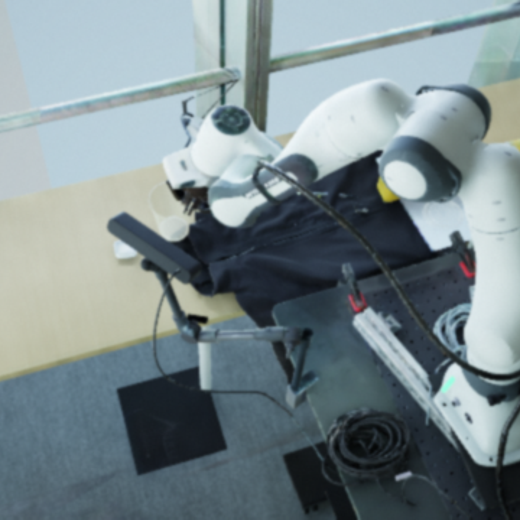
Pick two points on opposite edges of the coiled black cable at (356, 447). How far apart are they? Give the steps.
Real span ≈ 15.5 cm
Opposite edges: (328, 447), (409, 447)
Span in the image = 409 − 328 = 81 px
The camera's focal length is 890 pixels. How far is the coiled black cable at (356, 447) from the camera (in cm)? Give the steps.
Distance = focal length × real span / span in the image = 890 × 15.5 / 81 = 170.3 cm
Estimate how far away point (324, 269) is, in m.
2.024
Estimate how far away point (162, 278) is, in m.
1.530
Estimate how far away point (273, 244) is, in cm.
206.3
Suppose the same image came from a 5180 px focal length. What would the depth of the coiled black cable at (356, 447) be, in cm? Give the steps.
Distance = focal length × real span / span in the image = 5180 × 15.5 / 81 = 991.2 cm
